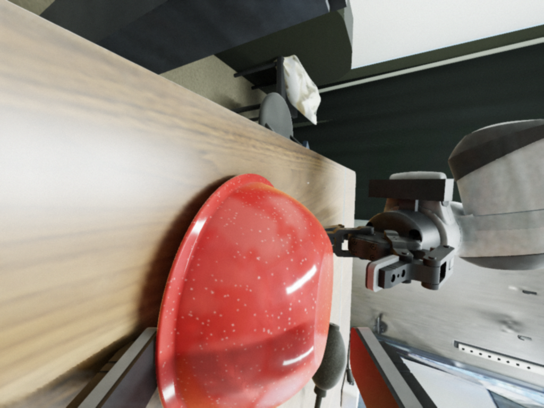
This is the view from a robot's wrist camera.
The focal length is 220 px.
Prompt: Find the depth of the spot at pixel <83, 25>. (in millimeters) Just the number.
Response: 453

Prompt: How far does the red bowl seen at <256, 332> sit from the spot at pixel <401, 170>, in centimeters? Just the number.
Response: 185.0

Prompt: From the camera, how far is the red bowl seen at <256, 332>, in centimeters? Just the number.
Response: 9.3

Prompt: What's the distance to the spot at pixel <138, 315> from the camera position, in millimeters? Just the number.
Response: 96

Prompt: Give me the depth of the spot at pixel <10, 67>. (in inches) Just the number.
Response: 2.4

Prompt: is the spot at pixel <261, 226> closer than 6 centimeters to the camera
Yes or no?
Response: No.

